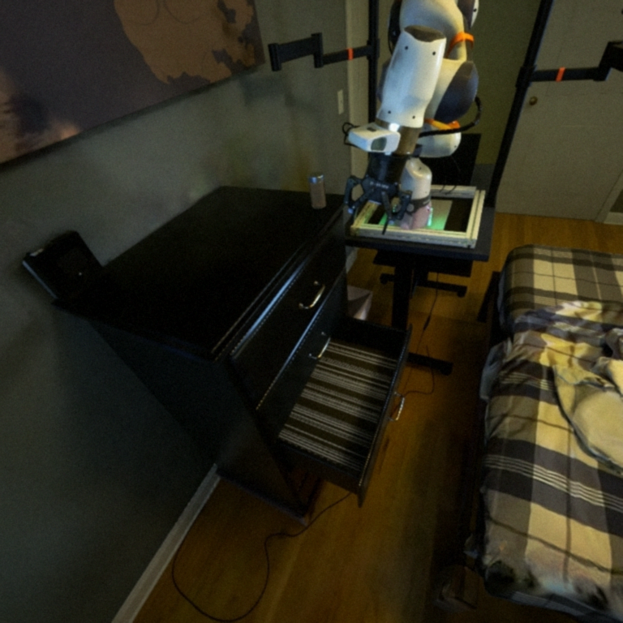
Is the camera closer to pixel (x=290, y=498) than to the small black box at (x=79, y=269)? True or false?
False.
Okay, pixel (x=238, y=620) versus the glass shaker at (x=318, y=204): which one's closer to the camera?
glass shaker at (x=318, y=204)
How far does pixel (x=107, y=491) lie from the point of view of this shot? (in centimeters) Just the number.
98
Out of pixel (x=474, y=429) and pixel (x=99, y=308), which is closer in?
pixel (x=99, y=308)
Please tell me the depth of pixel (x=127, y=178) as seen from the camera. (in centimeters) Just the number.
82
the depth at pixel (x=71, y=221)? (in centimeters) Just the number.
73
